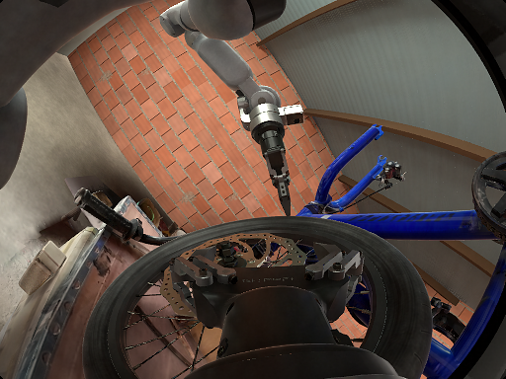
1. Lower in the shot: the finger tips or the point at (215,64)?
the finger tips
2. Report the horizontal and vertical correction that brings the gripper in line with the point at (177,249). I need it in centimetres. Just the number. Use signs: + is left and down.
+14.1, +4.8
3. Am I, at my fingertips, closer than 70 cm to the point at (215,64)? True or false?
true
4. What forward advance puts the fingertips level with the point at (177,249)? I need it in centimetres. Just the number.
10.5
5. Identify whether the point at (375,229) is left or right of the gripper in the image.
right
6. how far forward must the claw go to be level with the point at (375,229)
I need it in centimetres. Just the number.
6.4
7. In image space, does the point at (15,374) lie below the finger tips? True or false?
true
